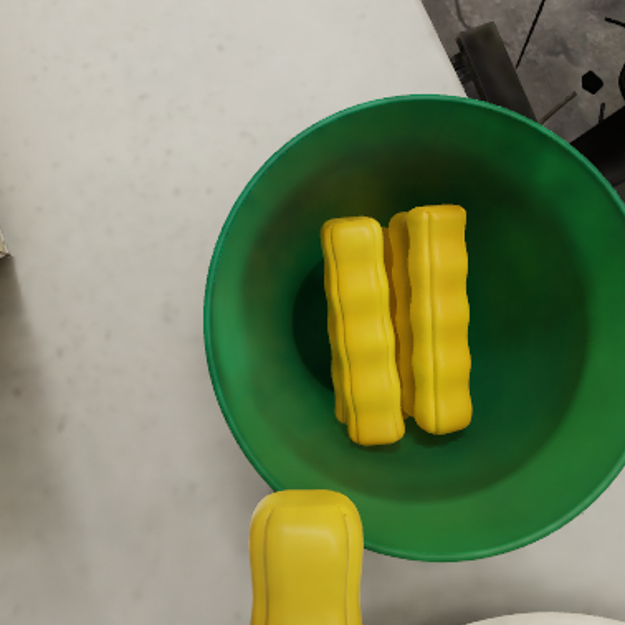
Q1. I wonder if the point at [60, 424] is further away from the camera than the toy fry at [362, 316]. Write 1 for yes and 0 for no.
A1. 1

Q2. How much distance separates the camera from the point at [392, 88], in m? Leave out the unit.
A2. 0.177

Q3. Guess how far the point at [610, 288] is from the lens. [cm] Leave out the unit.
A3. 10.5

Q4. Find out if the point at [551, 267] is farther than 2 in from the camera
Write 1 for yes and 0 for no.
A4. 1

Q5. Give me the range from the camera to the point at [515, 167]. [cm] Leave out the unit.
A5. 10.8

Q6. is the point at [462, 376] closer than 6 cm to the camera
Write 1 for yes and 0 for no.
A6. 0

